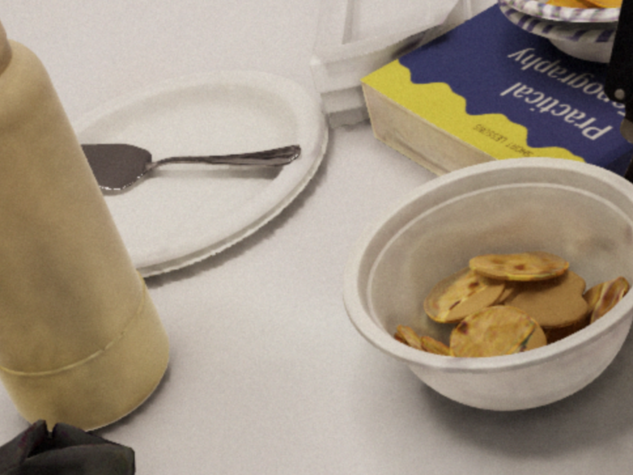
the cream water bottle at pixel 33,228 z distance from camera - 63.8 cm.
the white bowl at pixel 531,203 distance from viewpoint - 70.4 cm.
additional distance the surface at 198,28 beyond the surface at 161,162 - 17.1 cm.
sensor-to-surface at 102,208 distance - 68.0 cm.
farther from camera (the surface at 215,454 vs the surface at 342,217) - The surface at 342,217.
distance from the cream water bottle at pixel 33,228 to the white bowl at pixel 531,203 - 25.8 cm.
